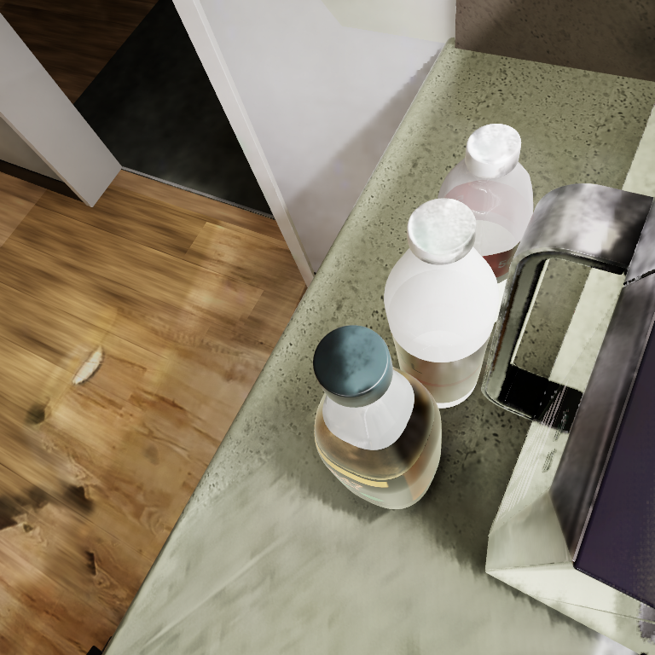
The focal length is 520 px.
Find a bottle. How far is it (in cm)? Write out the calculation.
Position in the image: (382, 469)
Opposite edges: (326, 465), (440, 421)
Span in the image = sqrt((440 - 326)^2 + (465 - 421)^2) = 122 px
Physical span ≈ 7.5 cm
Distance from the camera = focal length * physical span / span in the image = 520 * 7.5 / 122 = 32.0 cm
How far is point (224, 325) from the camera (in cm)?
151.7
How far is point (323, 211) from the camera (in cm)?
110.2
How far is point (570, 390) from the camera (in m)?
0.205
